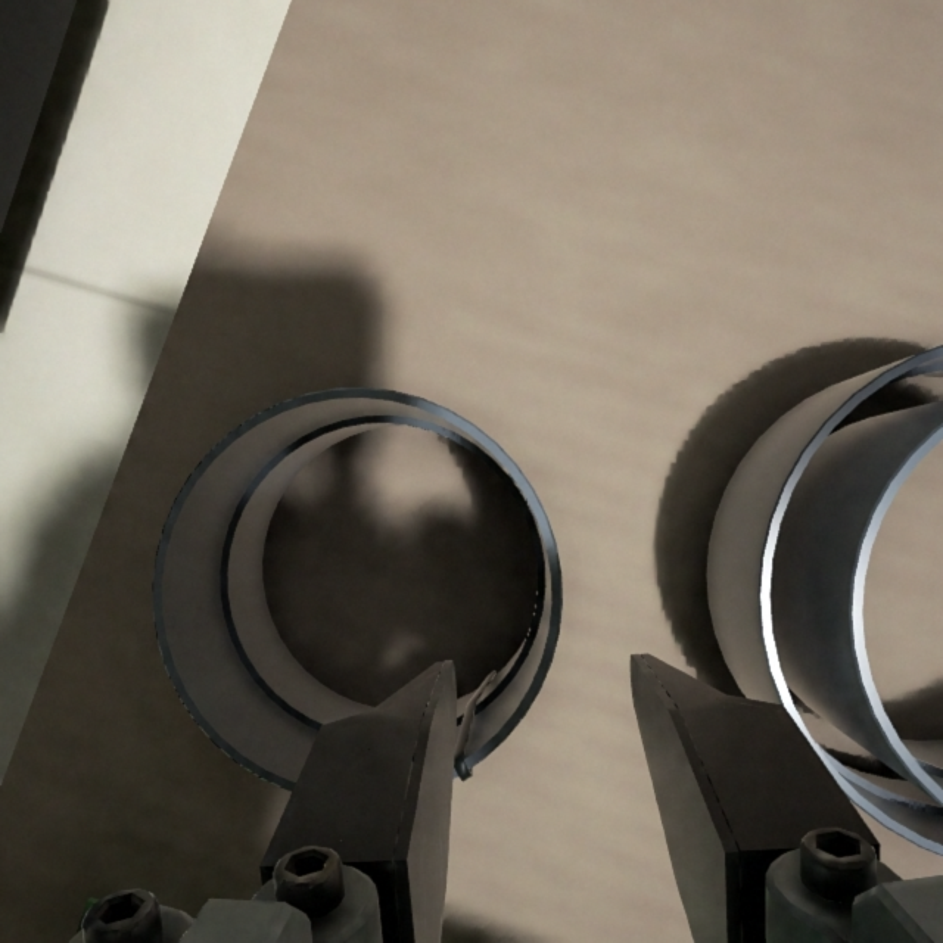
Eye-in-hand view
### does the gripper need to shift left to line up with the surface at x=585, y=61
no

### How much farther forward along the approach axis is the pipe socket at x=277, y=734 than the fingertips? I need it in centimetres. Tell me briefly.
About 3.9 cm, forward only.

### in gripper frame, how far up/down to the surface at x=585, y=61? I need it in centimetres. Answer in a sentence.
The gripper's vertical error to the surface at x=585, y=61, expressed in its own frame, is 11.5 cm up.

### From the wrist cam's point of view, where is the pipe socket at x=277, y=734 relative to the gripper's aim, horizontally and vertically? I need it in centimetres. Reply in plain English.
5.1 cm left and 3.0 cm down in the end effector's frame.

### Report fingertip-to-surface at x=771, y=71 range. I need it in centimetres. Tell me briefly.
About 17.1 cm from the surface at x=771, y=71.

